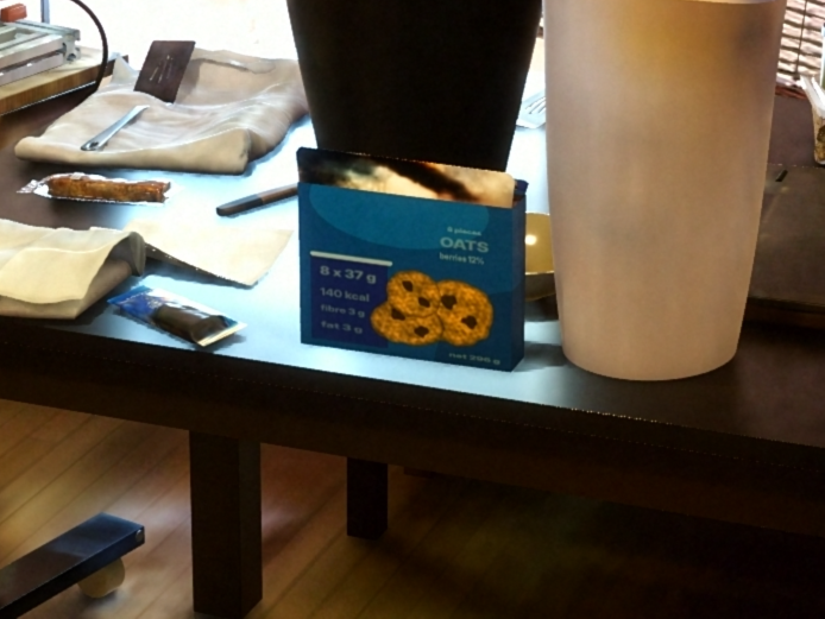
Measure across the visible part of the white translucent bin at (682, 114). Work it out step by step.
Actual size: about 17.5 cm
Edges: (546, 158), (767, 152)
Size in pixels = sqrt((767 - 546)^2 + (158 - 152)^2) = 221 px
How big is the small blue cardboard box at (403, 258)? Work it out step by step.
Actual size: about 19.2 cm
Edges: (298, 245), (525, 274)
Size in pixels = sqrt((525 - 298)^2 + (274 - 245)^2) = 229 px
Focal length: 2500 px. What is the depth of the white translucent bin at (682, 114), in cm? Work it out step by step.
Distance from the camera = focal length * actual size / size in pixels = 2500 * 17.5 / 221 = 198.0 cm
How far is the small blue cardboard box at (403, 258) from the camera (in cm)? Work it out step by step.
Distance from the camera = focal length * actual size / size in pixels = 2500 * 19.2 / 229 = 209.6 cm
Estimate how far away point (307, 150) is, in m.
2.080
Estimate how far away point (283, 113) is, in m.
2.712
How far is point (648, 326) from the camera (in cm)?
201.5
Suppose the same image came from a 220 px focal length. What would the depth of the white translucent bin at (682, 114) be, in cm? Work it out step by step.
Distance from the camera = focal length * actual size / size in pixels = 220 * 17.5 / 221 = 17.4 cm
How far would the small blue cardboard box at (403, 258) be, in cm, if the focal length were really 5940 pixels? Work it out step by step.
Distance from the camera = focal length * actual size / size in pixels = 5940 * 19.2 / 229 = 498.0 cm
